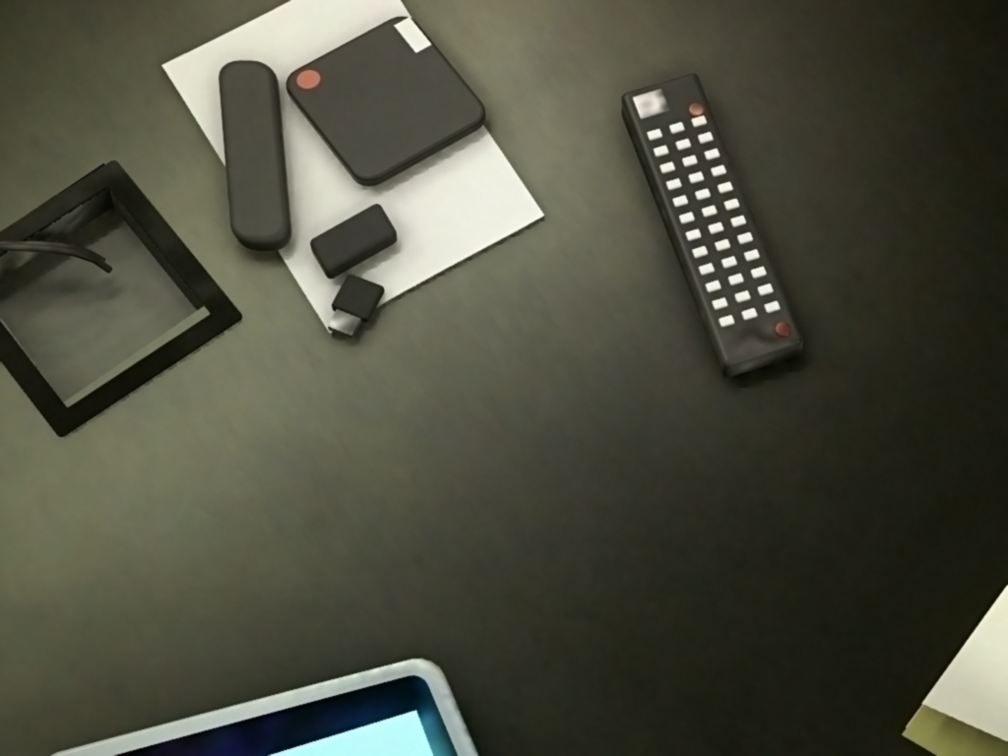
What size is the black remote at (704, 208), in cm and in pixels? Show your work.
Physical size: about 17.2 cm
Opposite edges: (656, 83), (765, 365)
Apparent size = sqrt((765 - 656)^2 + (365 - 83)^2) = 302 px
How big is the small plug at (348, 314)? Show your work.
Physical size: about 3.4 cm
Opposite edges: (339, 333), (367, 280)
Apparent size = sqrt((367 - 339)^2 + (333 - 280)^2) = 60 px
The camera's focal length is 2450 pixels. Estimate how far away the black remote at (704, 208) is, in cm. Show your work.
Distance from the camera = focal length * physical size / apparent size = 2450 * 17.2 / 302 = 139.5 cm
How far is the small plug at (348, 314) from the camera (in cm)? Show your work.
Distance from the camera = focal length * physical size / apparent size = 2450 * 3.4 / 60 = 138.8 cm
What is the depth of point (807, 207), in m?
1.340
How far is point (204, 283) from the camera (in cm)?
133.3
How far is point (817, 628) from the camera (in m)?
1.250
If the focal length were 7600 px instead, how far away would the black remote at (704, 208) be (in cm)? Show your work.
Distance from the camera = focal length * physical size / apparent size = 7600 * 17.2 / 302 = 432.8 cm
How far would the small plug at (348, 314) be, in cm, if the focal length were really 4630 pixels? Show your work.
Distance from the camera = focal length * physical size / apparent size = 4630 * 3.4 / 60 = 262.4 cm
